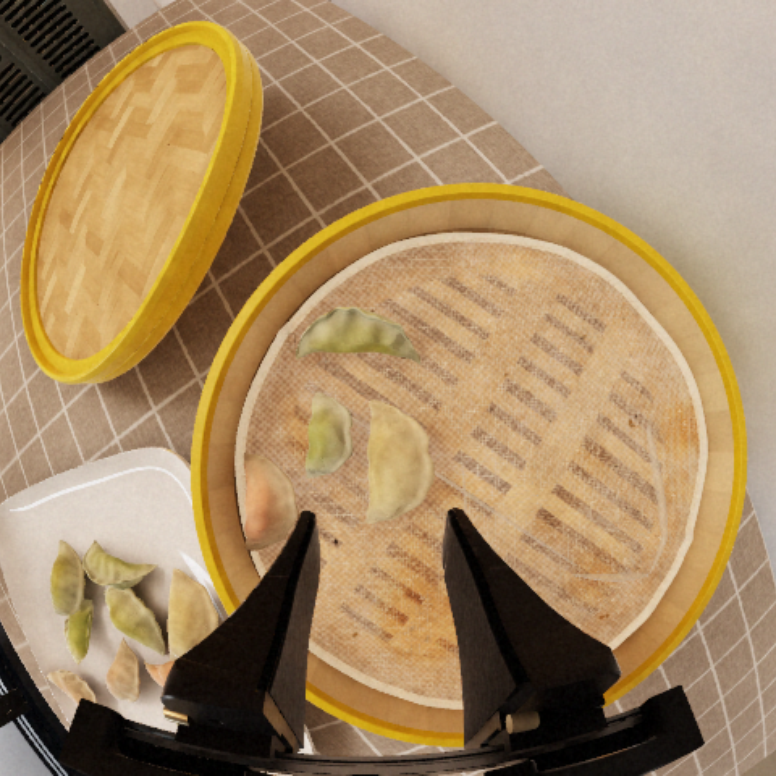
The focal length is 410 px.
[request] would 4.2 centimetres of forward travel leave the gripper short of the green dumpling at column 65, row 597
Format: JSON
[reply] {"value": false}
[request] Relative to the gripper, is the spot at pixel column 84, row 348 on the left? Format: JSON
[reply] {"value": true}
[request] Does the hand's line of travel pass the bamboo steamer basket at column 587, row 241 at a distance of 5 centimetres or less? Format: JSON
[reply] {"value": false}
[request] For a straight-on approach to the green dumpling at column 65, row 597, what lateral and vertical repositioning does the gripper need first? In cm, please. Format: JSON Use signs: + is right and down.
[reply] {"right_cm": -22.0, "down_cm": 12.8}
